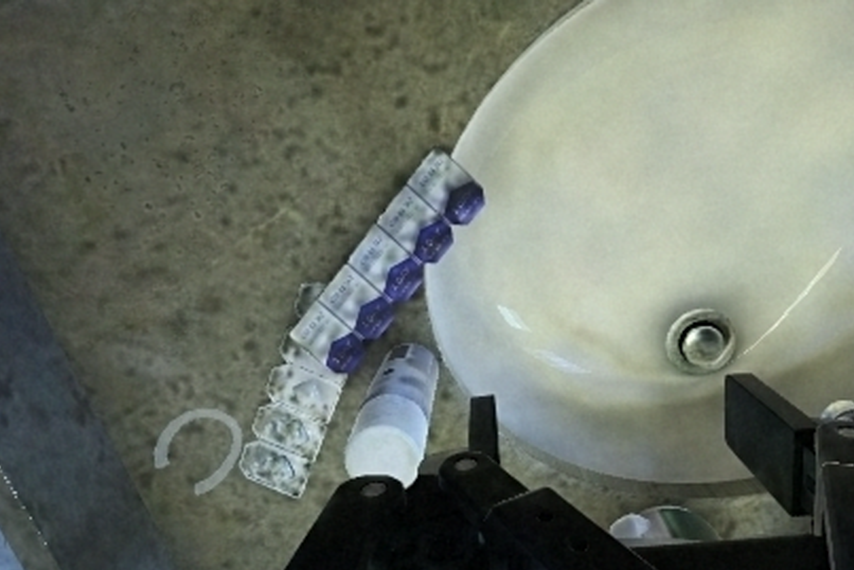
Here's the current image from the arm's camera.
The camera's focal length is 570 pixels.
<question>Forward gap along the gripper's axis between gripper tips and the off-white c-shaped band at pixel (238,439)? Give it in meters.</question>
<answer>0.186 m</answer>
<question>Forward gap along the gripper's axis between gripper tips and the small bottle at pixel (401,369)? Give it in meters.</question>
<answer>0.142 m</answer>
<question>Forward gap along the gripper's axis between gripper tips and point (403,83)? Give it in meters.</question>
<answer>0.193 m</answer>
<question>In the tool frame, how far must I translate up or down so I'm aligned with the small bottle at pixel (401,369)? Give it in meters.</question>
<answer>Down 0.038 m</answer>
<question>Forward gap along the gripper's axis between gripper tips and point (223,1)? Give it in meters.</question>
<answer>0.193 m</answer>
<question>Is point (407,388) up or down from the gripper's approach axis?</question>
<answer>Down</answer>
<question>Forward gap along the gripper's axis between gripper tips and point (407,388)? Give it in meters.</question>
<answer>0.117 m</answer>
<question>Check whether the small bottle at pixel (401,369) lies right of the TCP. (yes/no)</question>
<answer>No</answer>
